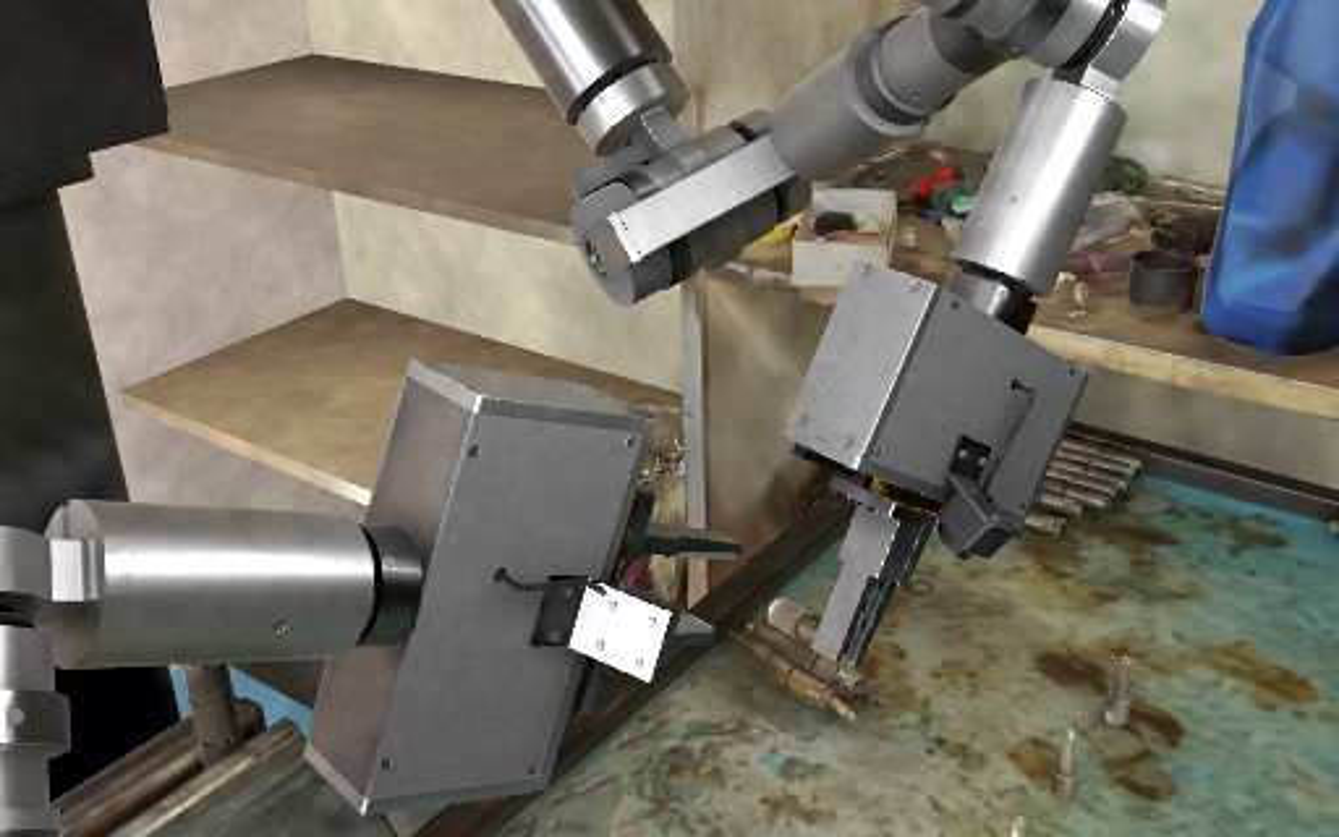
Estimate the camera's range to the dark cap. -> approximately 108.2 centimeters
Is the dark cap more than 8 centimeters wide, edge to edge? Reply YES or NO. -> NO
